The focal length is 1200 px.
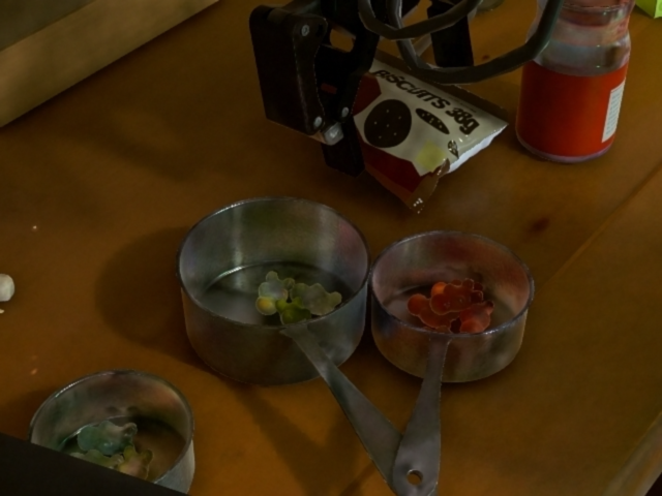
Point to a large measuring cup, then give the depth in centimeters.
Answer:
(219, 281), 56.5 centimeters

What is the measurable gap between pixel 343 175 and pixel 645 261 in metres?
0.162

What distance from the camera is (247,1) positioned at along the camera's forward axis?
77.2cm

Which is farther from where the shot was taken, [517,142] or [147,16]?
[147,16]

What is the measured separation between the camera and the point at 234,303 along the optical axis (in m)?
0.554

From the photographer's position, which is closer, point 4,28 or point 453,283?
point 453,283

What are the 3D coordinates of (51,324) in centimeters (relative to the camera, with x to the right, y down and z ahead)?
(-12.8, 3.5, 54.7)

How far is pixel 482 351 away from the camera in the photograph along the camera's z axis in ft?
1.650

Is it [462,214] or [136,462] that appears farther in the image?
[462,214]

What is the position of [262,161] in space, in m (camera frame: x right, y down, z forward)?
(-0.037, -0.046, 0.641)

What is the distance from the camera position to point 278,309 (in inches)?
21.27

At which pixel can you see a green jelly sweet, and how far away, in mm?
(106, 437), 482 mm

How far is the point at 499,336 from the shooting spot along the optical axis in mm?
502

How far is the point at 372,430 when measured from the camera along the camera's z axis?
18.00 inches

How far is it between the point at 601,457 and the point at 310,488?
0.392 ft

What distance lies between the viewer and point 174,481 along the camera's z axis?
45.5 cm

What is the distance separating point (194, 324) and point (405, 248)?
10.4cm

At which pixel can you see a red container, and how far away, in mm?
(591, 83), 602 mm

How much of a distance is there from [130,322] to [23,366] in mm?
52

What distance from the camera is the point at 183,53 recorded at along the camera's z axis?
0.724m

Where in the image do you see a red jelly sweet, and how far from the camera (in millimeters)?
(456, 295), 530 millimeters
